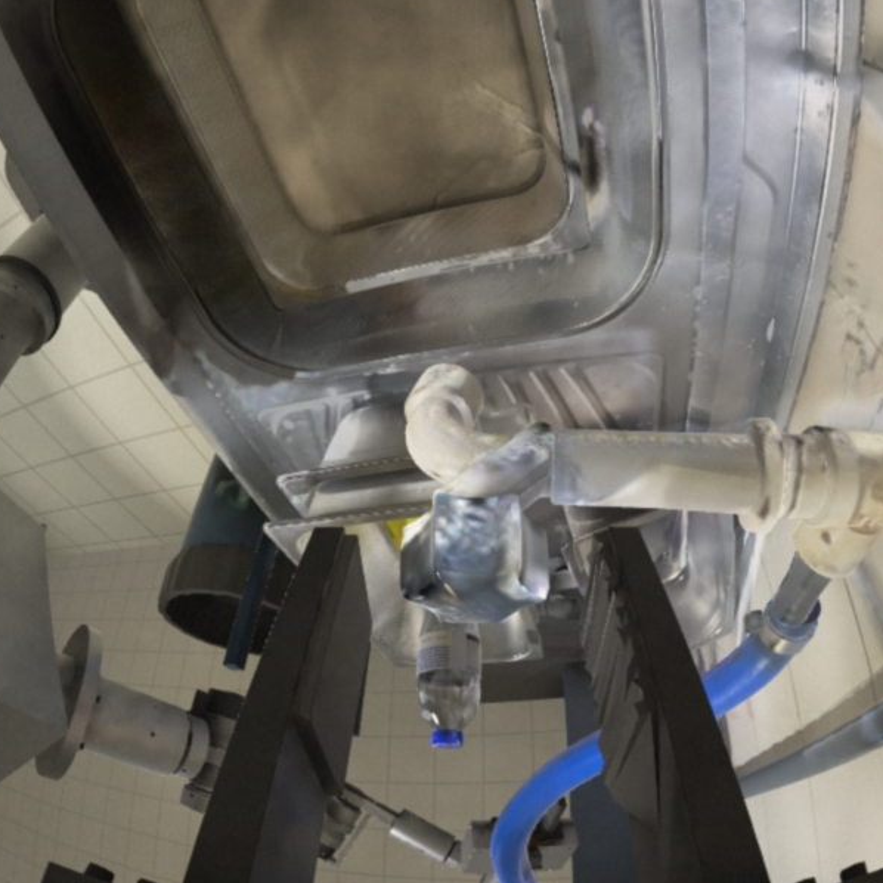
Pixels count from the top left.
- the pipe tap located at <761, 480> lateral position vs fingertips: right by 0.067 m
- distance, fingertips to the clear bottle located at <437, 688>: 0.418 m
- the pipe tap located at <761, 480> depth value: 0.119 m
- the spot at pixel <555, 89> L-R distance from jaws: right by 0.051 m
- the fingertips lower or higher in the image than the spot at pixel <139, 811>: higher
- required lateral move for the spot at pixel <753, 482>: right
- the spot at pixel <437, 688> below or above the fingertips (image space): below
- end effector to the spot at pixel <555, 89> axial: 0.294 m
